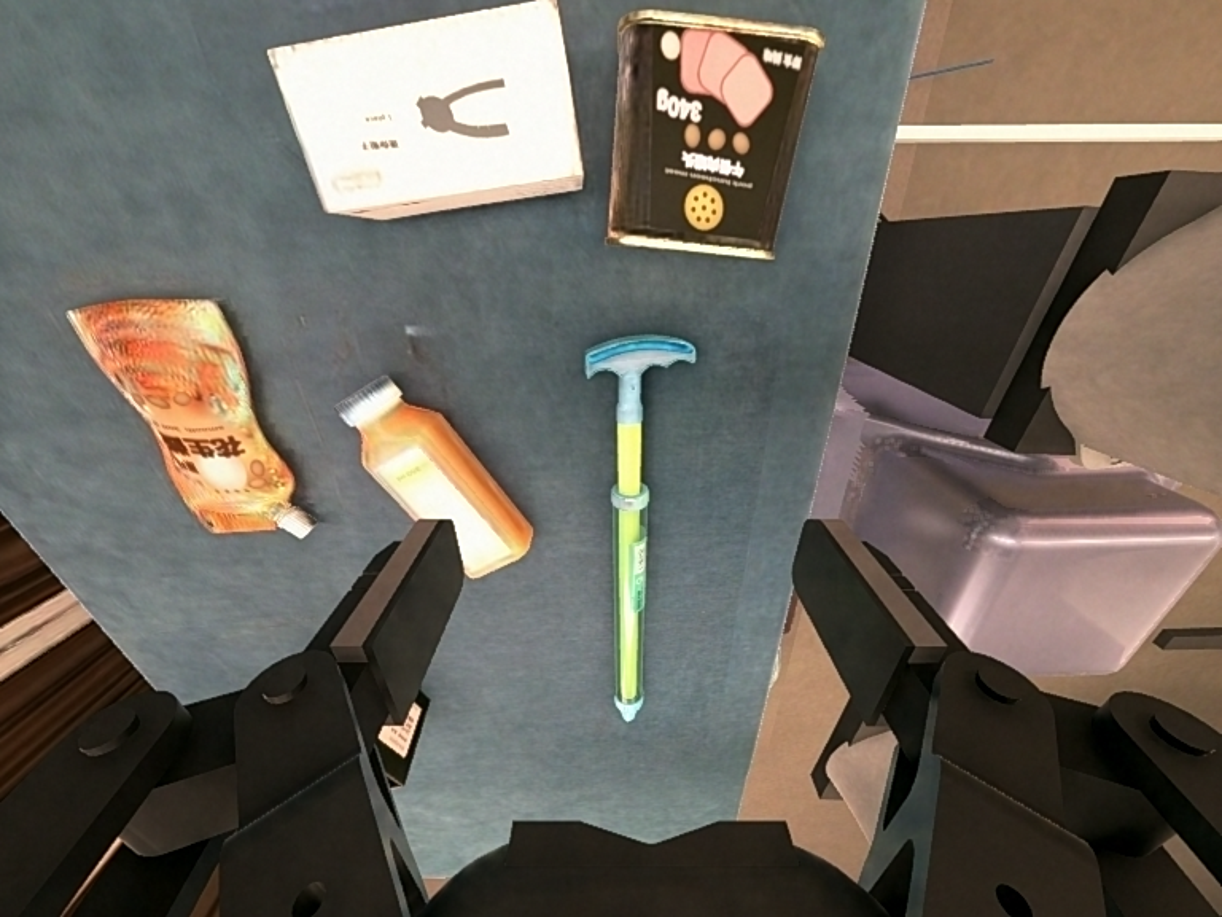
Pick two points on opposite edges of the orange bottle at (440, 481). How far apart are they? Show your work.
Real size ≈ 14.6 cm
Edge pixels: (376, 412), (513, 561)
Size in pixels = √((513 − 376)² + (561 − 412)²) = 202 px
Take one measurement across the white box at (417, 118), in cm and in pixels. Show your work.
Real size ≈ 12.8 cm
Edge pixels: (297, 138), (570, 93)
Size in pixels = √((570 − 297)² + (138 − 93)²) = 277 px
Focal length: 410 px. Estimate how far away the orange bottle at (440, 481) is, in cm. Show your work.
Depth = focal length × real size ÷ size in pixels = 410 × 14.6 ÷ 202 = 29.6 cm
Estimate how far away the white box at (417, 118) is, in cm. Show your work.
Depth = focal length × real size ÷ size in pixels = 410 × 12.8 ÷ 277 = 18.9 cm
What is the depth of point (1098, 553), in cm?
33.8
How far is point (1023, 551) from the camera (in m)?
0.34
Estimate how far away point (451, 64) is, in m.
0.18
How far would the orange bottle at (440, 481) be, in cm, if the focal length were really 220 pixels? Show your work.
Depth = focal length × real size ÷ size in pixels = 220 × 14.6 ÷ 202 = 15.9 cm
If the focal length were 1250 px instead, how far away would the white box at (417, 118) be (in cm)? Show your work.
Depth = focal length × real size ÷ size in pixels = 1250 × 12.8 ÷ 277 = 57.8 cm
